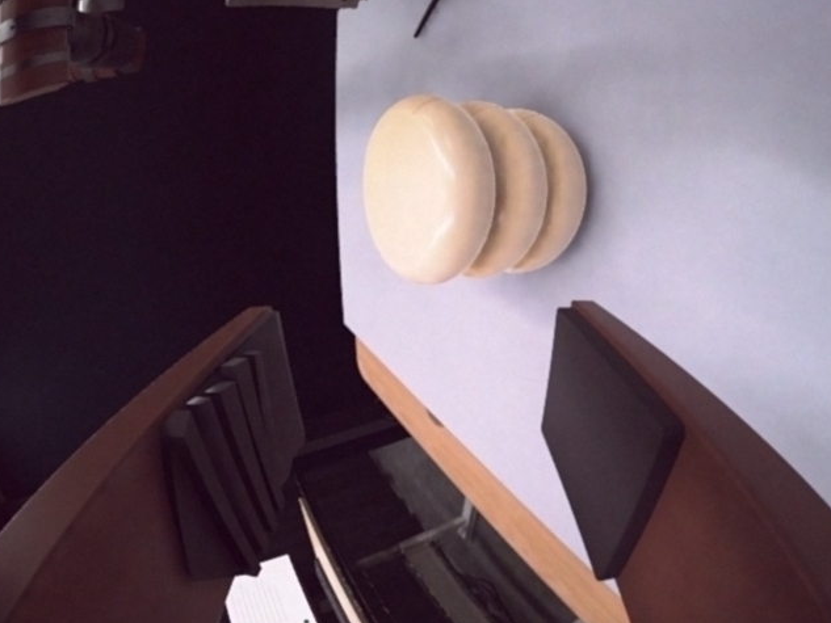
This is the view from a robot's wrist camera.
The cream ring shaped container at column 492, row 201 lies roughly 4.8 inches from the fingertips.
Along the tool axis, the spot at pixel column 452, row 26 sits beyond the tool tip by 10.8 inches.
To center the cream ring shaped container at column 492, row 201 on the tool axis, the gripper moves 1.2 inches to the right and 0.9 inches up.
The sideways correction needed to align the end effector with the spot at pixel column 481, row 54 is 1.6 inches to the right.
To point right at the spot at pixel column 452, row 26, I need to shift 0.9 inches to the right and 6.7 inches up.
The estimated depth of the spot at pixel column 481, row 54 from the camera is 8.9 inches.
